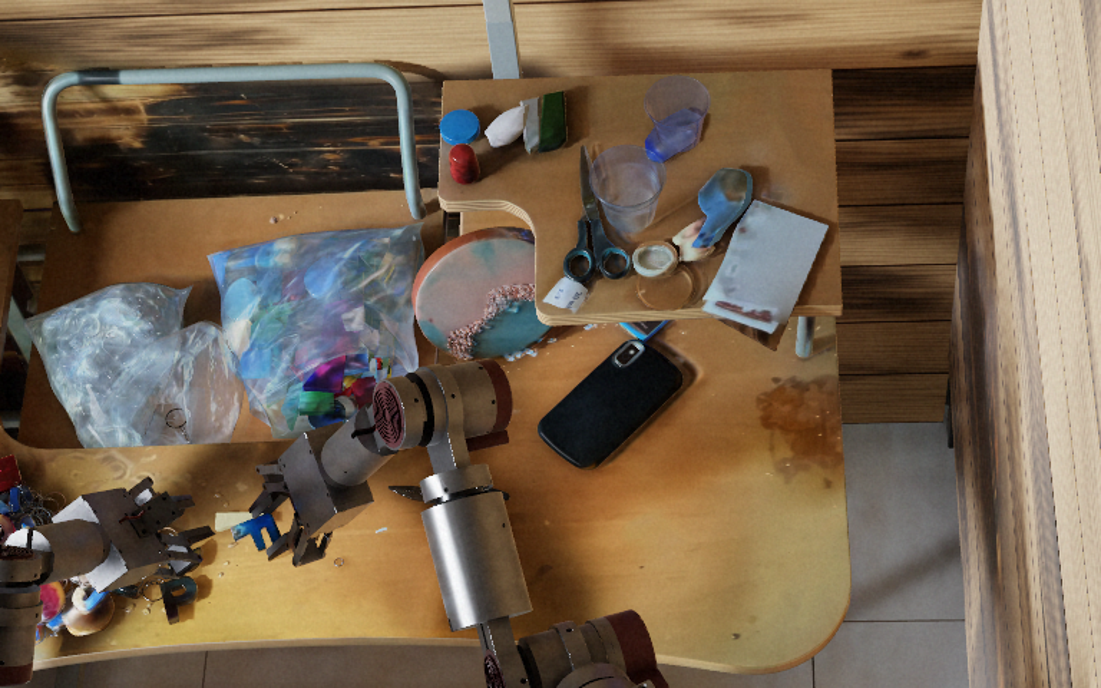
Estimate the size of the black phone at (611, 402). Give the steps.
True size ≈ 15.9 cm
Edge pixels: (557, 454), (663, 354)
Size in pixels = √((663 − 557)² + (454 − 354)²) = 146 px
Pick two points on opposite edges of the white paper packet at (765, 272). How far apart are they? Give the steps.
True size ≈ 8.6 cm
Edge pixels: (725, 255), (802, 288)
Size in pixels = √((802 − 725)² + (288 − 255)²) = 84 px
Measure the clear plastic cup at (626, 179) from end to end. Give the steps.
True size ≈ 8.4 cm
Edge pixels: (611, 224), (638, 146)
Size in pixels = √((638 − 611)² + (224 − 146)²) = 83 px
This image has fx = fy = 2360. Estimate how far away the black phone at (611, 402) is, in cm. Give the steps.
Depth = focal length × true size ÷ size in pixels = 2360 × 15.9 ÷ 146 = 257.0 cm
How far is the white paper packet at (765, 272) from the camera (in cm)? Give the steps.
Depth = focal length × true size ÷ size in pixels = 2360 × 8.6 ÷ 84 = 241.6 cm
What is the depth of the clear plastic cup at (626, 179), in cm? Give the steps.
Depth = focal length × true size ÷ size in pixels = 2360 × 8.4 ÷ 83 = 238.8 cm
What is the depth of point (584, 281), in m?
2.353
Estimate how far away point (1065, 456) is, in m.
1.868
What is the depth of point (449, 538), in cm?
200.2
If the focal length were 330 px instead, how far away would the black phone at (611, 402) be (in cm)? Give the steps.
Depth = focal length × true size ÷ size in pixels = 330 × 15.9 ÷ 146 = 35.9 cm
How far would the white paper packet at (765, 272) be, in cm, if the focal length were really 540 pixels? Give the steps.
Depth = focal length × true size ÷ size in pixels = 540 × 8.6 ÷ 84 = 55.3 cm
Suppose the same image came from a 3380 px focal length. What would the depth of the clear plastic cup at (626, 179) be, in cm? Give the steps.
Depth = focal length × true size ÷ size in pixels = 3380 × 8.4 ÷ 83 = 342.1 cm
